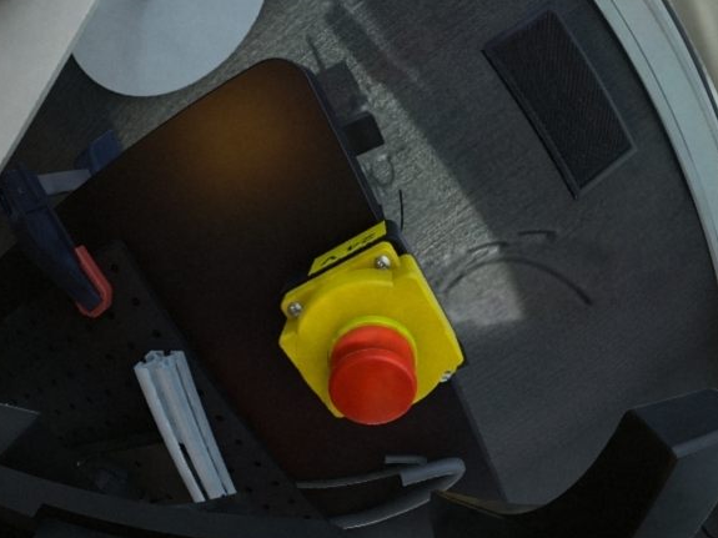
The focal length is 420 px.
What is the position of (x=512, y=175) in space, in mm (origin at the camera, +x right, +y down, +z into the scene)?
(406, -243, 1038)

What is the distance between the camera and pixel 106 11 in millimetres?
855

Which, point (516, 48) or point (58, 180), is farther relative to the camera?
point (516, 48)

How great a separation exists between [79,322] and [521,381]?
1.307 meters

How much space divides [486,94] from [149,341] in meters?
0.978

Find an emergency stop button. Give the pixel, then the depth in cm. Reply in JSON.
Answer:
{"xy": [350, 301], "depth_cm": 18.2}

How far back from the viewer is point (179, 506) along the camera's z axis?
90 millimetres

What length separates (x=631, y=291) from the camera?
3.810 feet

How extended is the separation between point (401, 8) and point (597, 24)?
0.545 metres

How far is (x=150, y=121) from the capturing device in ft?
3.249

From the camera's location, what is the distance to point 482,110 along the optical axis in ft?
3.209

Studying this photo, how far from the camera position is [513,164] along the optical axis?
3.370 feet

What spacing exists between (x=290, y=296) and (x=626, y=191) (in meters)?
1.197

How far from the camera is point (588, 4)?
0.845 metres

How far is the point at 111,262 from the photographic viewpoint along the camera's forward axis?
0.230 m

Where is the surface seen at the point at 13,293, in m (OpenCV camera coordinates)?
(-0.273, 0.023, 0.254)

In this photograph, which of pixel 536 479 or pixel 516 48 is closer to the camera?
pixel 516 48

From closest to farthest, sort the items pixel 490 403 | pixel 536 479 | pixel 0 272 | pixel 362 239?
1. pixel 362 239
2. pixel 0 272
3. pixel 490 403
4. pixel 536 479
